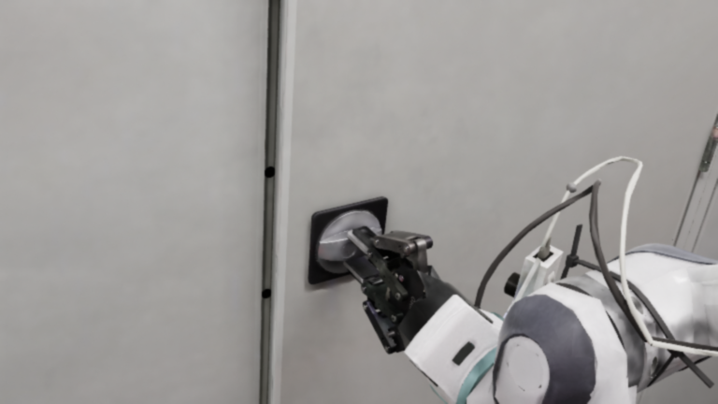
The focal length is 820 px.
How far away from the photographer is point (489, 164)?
0.896 m

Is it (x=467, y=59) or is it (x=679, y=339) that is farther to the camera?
(x=467, y=59)

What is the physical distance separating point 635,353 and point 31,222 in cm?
48.9

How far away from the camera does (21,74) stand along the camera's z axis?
62.6 centimetres

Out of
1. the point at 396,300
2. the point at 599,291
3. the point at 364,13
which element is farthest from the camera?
the point at 396,300

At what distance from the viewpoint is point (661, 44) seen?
94.3 centimetres

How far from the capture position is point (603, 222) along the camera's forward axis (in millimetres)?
1060

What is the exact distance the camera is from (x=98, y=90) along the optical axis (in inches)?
26.01

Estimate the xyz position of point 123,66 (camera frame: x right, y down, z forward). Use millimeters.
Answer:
(-188, -108, 661)

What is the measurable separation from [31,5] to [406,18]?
1.035 ft

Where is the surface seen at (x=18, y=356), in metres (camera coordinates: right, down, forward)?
(-0.311, 0.141, 0.752)

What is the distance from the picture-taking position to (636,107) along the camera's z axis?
97.7 cm

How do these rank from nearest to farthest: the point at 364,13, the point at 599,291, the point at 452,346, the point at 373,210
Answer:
1. the point at 599,291
2. the point at 452,346
3. the point at 364,13
4. the point at 373,210

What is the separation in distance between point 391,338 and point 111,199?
0.292 metres

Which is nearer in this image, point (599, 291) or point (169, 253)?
point (599, 291)

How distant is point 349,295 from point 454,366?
25.1 centimetres

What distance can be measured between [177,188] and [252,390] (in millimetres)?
288

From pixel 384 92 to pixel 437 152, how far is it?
0.107 metres

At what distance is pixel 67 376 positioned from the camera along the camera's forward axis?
78.9 centimetres

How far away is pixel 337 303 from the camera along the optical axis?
2.899ft

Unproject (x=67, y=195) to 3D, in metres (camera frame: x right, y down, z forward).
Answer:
(-0.245, -0.005, 0.695)

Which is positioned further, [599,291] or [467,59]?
[467,59]

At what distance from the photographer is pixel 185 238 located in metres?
0.773
